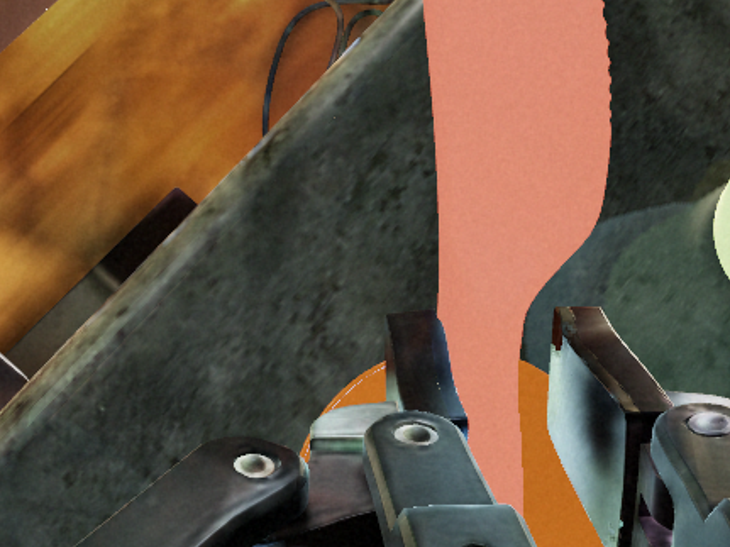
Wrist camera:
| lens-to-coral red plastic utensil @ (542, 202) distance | 0.145 m. |
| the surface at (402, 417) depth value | 0.128 m. |
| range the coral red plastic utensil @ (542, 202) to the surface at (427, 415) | 0.034 m. |
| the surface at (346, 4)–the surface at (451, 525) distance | 1.357 m. |
